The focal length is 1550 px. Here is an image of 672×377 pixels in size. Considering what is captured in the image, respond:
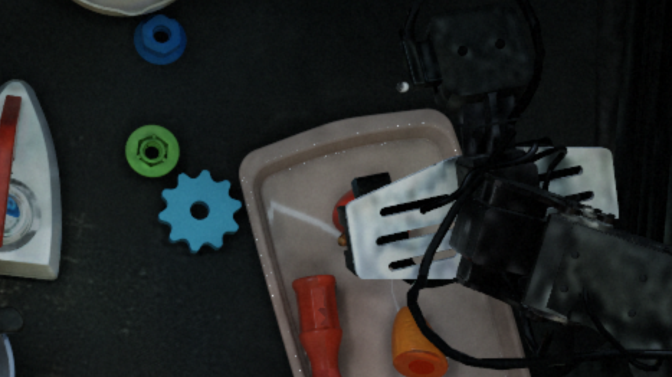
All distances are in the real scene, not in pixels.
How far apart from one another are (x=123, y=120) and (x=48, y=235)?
0.098 m

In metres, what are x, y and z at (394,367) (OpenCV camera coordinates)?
(0.038, 0.115, 0.997)

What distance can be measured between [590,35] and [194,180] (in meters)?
0.300

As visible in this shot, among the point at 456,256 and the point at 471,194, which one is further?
the point at 456,256

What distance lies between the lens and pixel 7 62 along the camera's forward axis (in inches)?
39.63

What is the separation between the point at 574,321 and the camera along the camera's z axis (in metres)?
0.703

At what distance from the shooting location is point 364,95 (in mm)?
1048

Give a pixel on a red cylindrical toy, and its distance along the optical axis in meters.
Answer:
(315,341), 0.976 meters

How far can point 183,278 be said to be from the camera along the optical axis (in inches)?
39.25

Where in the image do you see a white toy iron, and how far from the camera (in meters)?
(15, 239), 0.953 meters

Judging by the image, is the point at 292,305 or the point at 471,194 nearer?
the point at 471,194

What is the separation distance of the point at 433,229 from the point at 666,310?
0.360 m

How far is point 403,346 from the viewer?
3.232 ft

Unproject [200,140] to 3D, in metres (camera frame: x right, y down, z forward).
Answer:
(-0.089, -0.032, 1.020)

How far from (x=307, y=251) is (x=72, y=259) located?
0.151 m

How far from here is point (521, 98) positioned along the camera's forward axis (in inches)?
31.33

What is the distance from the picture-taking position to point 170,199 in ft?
3.270

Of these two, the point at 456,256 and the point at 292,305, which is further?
the point at 292,305

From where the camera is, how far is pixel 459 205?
2.517 ft
